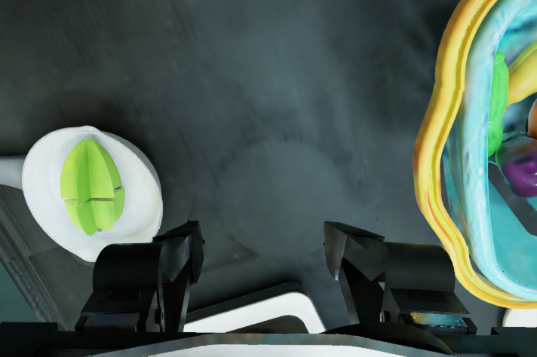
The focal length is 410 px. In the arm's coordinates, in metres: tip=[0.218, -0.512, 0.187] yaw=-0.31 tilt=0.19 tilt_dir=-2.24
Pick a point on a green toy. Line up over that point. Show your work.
Green toy: pixel (95, 176)
Where the gripper would land: (269, 140)
Gap right in the image ≈ -0.134 m
Gap up in the image ≈ -0.021 m
Image right, in the arm's axes = (cos(yaw), sin(yaw)) = (cos(-0.31), sin(-0.31)) = (0.952, -0.305)
Image up, in the arm's axes = (-sin(yaw), cos(yaw)) = (0.305, 0.952)
Move = gap right * image right + gap up * image up = -0.134 * (0.952, -0.305) + (-0.021) * (0.305, 0.952) = (-0.134, 0.021) m
New position = tip + move = (0.218, -0.512) + (-0.134, 0.021) = (0.084, -0.491) m
Distance to move = sqrt((-0.134)^2 + 0.021^2) = 0.136 m
Lined up already (within 0.02 m)? 0.136 >= 0.02, so no
